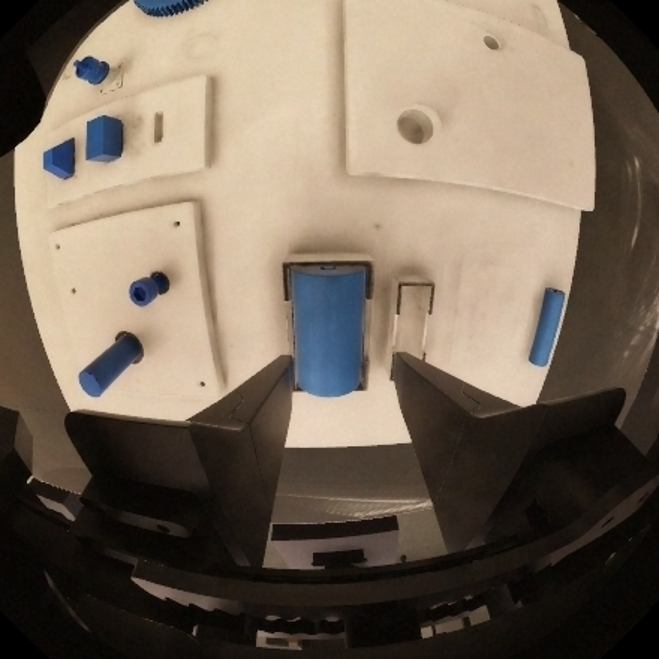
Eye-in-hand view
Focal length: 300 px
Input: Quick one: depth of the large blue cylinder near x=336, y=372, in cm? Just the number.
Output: 13.1
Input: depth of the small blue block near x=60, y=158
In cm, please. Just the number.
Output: 9.3
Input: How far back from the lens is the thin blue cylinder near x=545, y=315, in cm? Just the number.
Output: 14.8
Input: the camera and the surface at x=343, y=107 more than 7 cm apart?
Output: yes
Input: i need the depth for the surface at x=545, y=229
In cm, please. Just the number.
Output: 13.7
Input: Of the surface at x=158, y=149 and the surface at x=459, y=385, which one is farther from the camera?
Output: surface at x=158, y=149
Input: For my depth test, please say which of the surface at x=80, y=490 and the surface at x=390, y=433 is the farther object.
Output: surface at x=80, y=490
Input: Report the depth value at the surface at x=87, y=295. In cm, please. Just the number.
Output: 13.5
